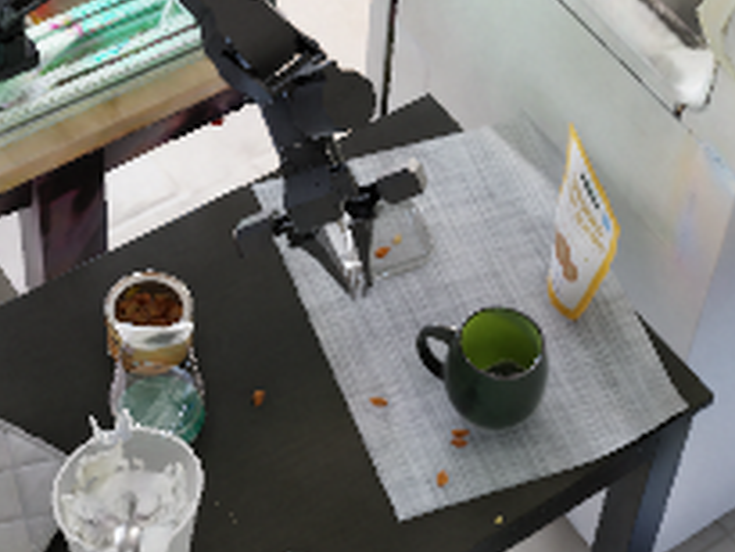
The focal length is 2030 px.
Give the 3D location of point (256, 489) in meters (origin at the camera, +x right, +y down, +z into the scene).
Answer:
(-0.108, 0.208, 2.008)

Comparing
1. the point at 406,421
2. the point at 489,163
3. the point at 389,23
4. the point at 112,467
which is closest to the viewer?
the point at 112,467

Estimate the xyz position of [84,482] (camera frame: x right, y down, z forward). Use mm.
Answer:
(-260, 189, 1904)

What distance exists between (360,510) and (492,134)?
1.681 ft

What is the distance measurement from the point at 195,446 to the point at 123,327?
137 millimetres

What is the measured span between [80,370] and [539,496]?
1.575 ft

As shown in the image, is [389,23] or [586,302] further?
[389,23]

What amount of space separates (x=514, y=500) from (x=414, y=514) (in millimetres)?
101

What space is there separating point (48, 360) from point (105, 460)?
211mm

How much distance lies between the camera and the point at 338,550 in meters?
1.972

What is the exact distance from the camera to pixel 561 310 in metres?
2.142

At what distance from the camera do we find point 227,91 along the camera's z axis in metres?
2.400

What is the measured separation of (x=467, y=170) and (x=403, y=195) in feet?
1.257

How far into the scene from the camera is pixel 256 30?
187.1cm

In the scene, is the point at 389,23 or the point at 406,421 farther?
the point at 389,23

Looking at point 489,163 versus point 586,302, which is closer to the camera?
point 586,302

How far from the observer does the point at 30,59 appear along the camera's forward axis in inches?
89.25

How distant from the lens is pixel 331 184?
1852 millimetres

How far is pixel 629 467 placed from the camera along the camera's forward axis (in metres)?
2.136

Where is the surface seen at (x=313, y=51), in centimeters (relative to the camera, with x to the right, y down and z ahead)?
(-5.0, -20.9, 188.9)

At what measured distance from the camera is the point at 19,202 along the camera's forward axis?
2330 mm

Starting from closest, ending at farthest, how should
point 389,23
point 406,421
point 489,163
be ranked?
point 406,421
point 489,163
point 389,23

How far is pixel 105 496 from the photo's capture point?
1924mm
